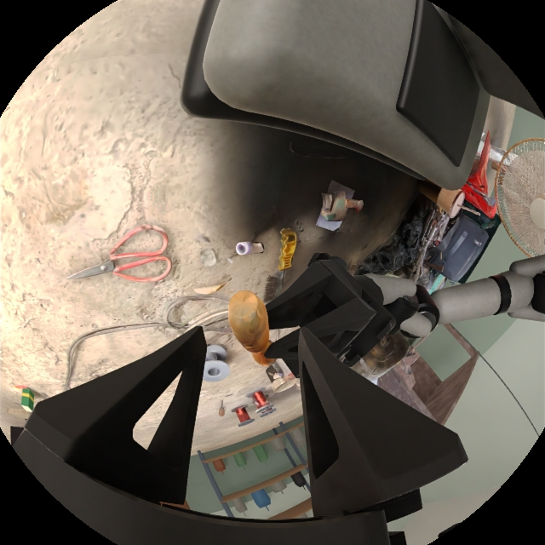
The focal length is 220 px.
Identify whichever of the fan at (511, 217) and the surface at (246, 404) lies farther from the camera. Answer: Probably the surface at (246, 404).
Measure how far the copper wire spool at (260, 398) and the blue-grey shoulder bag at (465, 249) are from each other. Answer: Close to 109.6 cm.
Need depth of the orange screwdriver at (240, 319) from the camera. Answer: The camera is 9.8 cm from the orange screwdriver at (240, 319).
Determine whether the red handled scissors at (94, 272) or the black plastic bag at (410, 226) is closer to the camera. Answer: It looks like the red handled scissors is nearer.
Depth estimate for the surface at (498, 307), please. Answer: Roughly 19.4 cm.
